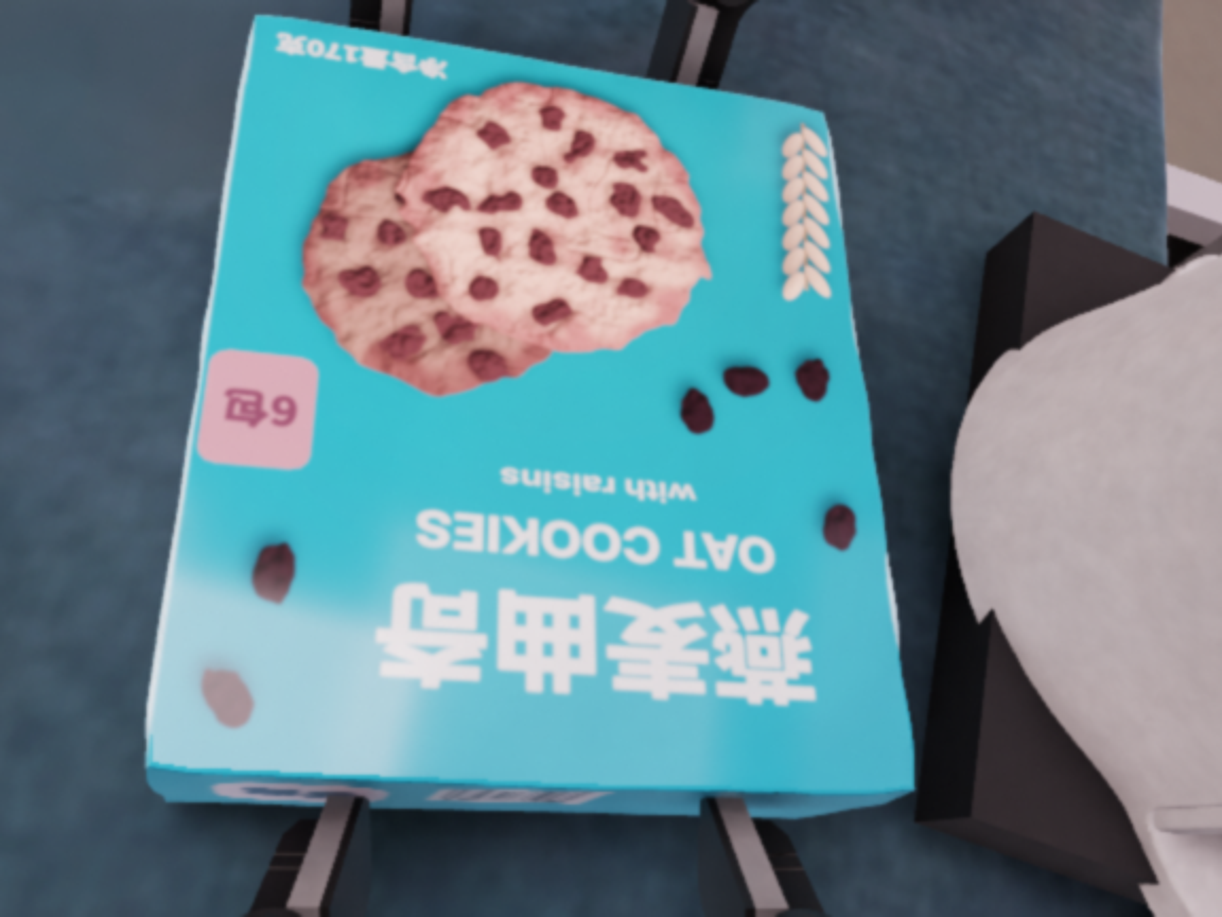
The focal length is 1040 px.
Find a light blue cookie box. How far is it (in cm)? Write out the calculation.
Location: (609, 595)
Endpoints: (193, 407), (869, 428)
Span in the image = √((869 - 193)² + (428 - 407)²) = 676 px
Actual span ≈ 13.2 cm
Depth = focal length · actual span / span in the image = 1040 · 13.2 / 676 = 20.3 cm
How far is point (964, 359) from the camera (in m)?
0.300
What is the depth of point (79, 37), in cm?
27.3
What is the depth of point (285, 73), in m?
0.216
